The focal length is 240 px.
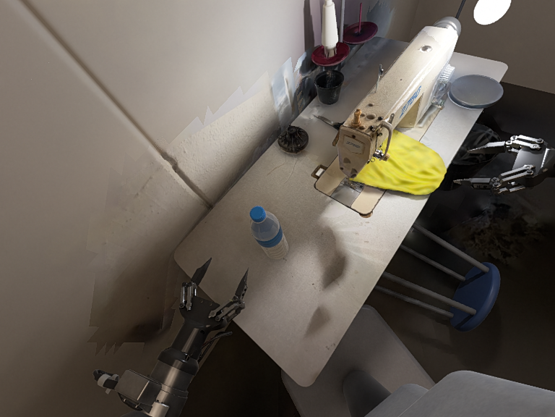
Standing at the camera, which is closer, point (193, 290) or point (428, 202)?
point (193, 290)

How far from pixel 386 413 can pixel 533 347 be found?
121.4 cm

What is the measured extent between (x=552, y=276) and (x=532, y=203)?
411mm

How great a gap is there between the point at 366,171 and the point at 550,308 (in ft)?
4.00

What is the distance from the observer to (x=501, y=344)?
1.08 meters

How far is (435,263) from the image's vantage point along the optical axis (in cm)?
122.2

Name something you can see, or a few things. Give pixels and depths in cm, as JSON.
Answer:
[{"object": "black ribbed dome", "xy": [291, 142], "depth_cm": 78.1}, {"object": "white thread cone", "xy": [327, 35], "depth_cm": 75.3}, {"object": "stool", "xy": [478, 294], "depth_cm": 97.4}, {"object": "black plastic pot", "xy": [328, 79], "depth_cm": 87.8}, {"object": "beige sewing machine", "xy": [411, 98], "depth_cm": 56.3}, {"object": "clear water bottle", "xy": [268, 240], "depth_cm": 50.4}]

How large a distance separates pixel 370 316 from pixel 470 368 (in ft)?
1.79

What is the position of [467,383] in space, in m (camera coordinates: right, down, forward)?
(0.206, 0.190, 0.258)

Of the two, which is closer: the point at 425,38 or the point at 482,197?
the point at 425,38

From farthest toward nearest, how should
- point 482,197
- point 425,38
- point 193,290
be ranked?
1. point 482,197
2. point 425,38
3. point 193,290

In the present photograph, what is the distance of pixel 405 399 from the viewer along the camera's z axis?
14.76 inches

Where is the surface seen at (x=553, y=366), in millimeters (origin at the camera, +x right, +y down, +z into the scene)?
(1179, 674, 1012)

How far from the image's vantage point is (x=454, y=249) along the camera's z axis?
102.7 centimetres

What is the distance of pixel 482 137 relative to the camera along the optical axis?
1.28 meters

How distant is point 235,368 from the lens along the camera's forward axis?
1214 millimetres

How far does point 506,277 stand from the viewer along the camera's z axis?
119.1 centimetres

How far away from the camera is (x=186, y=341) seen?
0.39m
